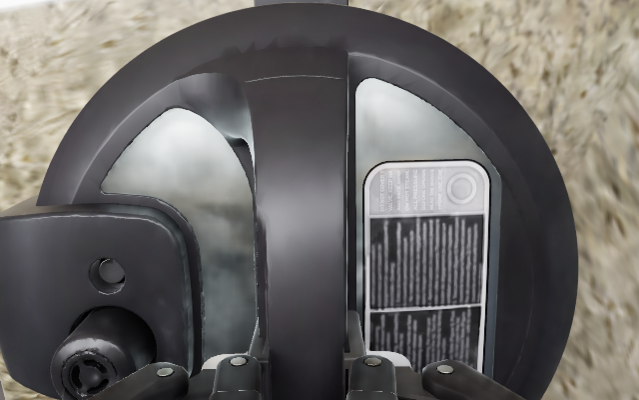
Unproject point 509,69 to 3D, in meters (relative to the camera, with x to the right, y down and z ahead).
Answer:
(0.103, -0.071, 0.326)

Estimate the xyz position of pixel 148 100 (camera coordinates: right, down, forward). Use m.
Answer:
(-0.062, -0.036, 0.217)

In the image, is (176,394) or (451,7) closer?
(176,394)

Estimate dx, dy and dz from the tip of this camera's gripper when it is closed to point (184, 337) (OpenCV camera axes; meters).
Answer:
(-0.046, 0.003, 0.014)

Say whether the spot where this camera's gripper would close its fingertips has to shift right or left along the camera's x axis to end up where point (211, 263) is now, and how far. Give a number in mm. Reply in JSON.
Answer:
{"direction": "left", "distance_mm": 37}

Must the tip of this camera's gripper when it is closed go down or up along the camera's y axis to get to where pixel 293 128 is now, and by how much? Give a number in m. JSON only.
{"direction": "up", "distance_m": 0.070}

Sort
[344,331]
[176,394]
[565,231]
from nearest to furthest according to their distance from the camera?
[176,394] → [344,331] → [565,231]

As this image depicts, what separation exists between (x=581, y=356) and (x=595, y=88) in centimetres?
15.5

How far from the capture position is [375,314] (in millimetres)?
229

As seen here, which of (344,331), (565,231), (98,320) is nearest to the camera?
(344,331)

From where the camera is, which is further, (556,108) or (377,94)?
(556,108)

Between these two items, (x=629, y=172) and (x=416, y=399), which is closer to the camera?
(x=416, y=399)

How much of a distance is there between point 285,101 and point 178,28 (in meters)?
0.16

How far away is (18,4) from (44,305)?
0.18 meters

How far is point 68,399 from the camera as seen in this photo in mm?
202

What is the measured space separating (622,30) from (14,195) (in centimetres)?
34.5

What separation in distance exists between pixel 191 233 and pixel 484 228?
0.11 m

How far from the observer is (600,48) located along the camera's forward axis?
0.33m

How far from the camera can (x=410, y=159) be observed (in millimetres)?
221

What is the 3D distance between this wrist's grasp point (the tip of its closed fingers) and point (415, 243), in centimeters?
5.4

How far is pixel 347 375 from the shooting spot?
0.17m

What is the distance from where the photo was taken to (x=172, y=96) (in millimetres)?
216

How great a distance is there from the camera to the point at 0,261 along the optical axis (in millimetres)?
225

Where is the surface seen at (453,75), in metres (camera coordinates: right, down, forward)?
(0.049, -0.046, 0.220)

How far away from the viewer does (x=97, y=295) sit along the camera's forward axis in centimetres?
21.8

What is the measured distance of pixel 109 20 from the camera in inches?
12.60

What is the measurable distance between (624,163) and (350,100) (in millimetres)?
199
